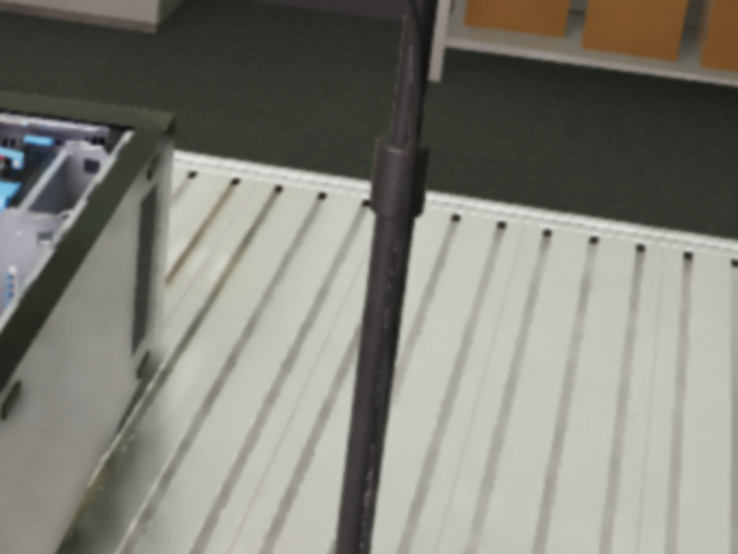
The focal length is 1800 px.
Work out which of the spot at pixel (734, 316) and the spot at pixel (126, 379) is closer to the camera.
a. the spot at pixel (734, 316)
b. the spot at pixel (126, 379)

b. the spot at pixel (126, 379)

Work out which of the spot at pixel (213, 244) and the spot at pixel (617, 511) is closer to the camera.
a. the spot at pixel (213, 244)
b. the spot at pixel (617, 511)

b. the spot at pixel (617, 511)

Work out which of the spot at pixel (53, 494) and the spot at pixel (194, 344) is closer to the camera.
a. the spot at pixel (194, 344)
b. the spot at pixel (53, 494)

b. the spot at pixel (53, 494)

what is distance of the spot at pixel (140, 337) to the camera
a. 1.99 metres
b. 3.22 metres
c. 1.23 metres
d. 0.76 metres

c. 1.23 metres

Any idea how far the spot at pixel (126, 379) is from the spot at pixel (53, 494)?
a. 0.55 metres
b. 0.33 metres
c. 0.19 metres
d. 0.93 metres

c. 0.19 metres

